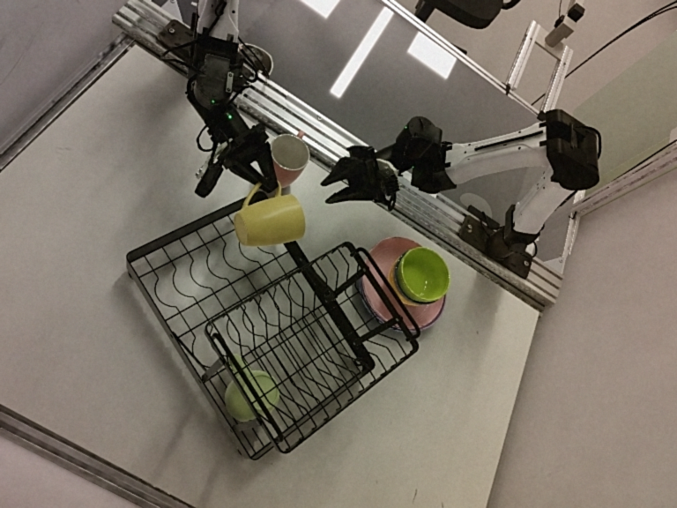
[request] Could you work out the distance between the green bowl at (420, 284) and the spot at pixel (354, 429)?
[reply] ~0.317 m
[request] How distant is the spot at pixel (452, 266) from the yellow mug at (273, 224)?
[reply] approx 0.514 m
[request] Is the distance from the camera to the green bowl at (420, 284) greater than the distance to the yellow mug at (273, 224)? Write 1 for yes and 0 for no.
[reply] 1
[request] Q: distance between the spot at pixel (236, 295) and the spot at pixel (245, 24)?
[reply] 0.668 m
